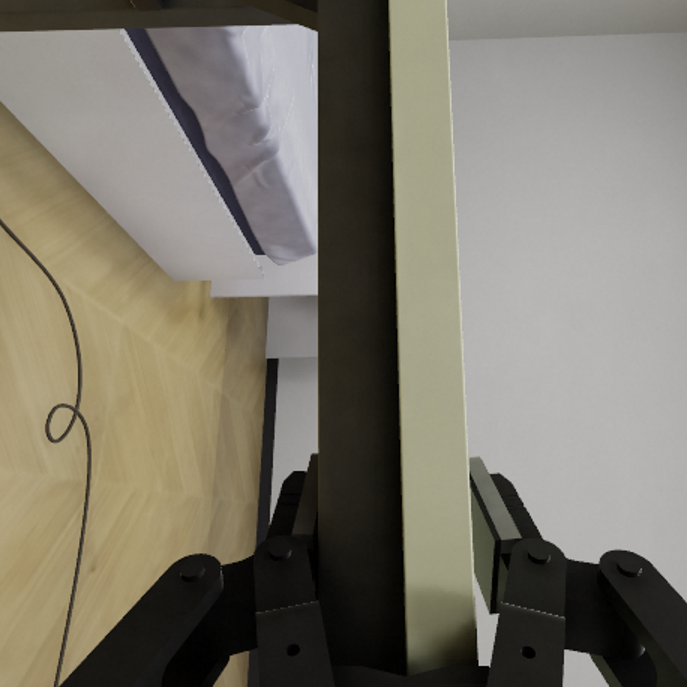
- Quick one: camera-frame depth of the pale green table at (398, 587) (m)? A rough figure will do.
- About 0.14 m.
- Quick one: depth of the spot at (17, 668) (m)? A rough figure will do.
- About 1.23 m.
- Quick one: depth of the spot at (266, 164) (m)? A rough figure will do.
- About 1.38 m.
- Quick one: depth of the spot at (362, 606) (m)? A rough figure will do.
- About 0.14 m.
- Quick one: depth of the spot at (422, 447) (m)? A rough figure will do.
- About 0.13 m.
